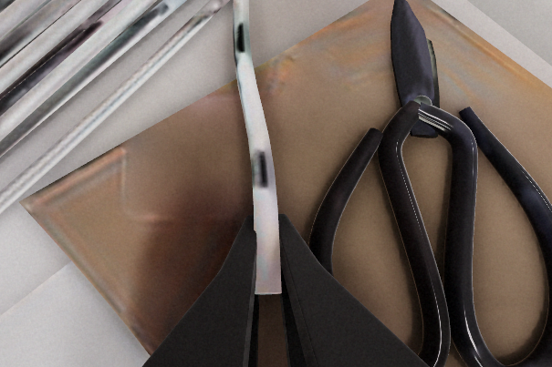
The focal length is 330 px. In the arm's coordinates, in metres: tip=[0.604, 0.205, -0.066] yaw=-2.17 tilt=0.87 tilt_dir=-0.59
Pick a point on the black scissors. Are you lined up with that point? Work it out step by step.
Black scissors: pixel (408, 47)
Going straight down, the gripper lands at: (266, 229)
Gap right in the image ≈ 0.060 m
Gap up in the image ≈ 0.069 m
Image right, in the arm's axes = (cos(yaw), sin(yaw)) = (cos(-2.17), sin(-2.17)) = (-0.564, -0.826)
Image up, in the arm's axes = (-sin(yaw), cos(yaw)) = (0.826, -0.564)
Move = gap right · image right + gap up · image up = 0.060 · (-0.564, -0.826) + 0.069 · (0.826, -0.564) = (0.023, -0.088) m
New position = tip + move = (0.604, 0.205) + (0.023, -0.088) = (0.627, 0.117) m
Length of the move = √(0.023² + (-0.088)²) = 0.091 m
Lined up (within 0.02 m)? 0.091 ≥ 0.02, so no
